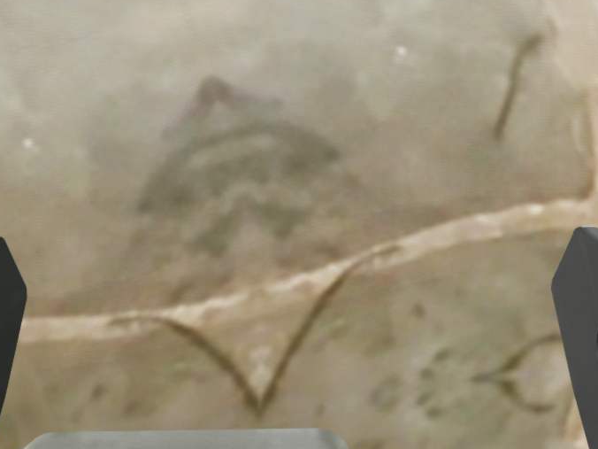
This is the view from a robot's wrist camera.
(1) What's the depth of the spot at pixel 595,360 in this frame? Roughly is fine.
Solution: Approximately 8 cm.
(2) i need the depth for the spot at pixel 295,443
Roughly is fine.
Solution: 81 cm, roughly.
(3) From the viewpoint of this shot, is the spot at pixel 312,445 under 50 cm away?
Solution: No.
(4) How far off is the spot at pixel 49,448 from whoever took this picture? Roughly is fine.
Solution: The spot at pixel 49,448 sits about 81 cm away.
(5) whether the spot at pixel 582,282 is farther from the viewer than the spot at pixel 126,432
Solution: No.
(6) Is the spot at pixel 268,445 less than 100 cm away from where the picture was taken?
Solution: Yes.
